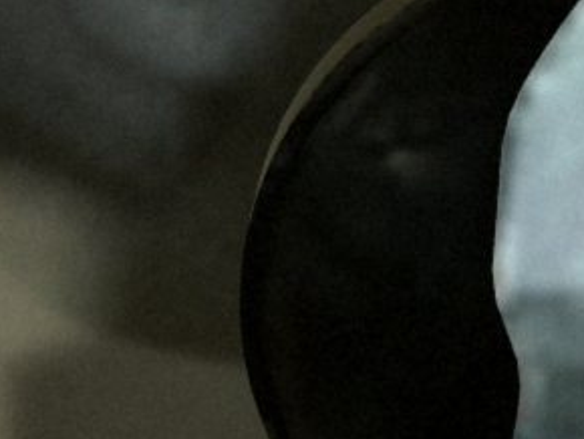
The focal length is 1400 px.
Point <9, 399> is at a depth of 27.5cm.
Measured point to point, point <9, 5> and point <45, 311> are 5.8cm apart.
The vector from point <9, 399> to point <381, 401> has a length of 12.5cm.
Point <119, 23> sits 25.7cm from the camera.
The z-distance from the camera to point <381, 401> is 17.0cm.
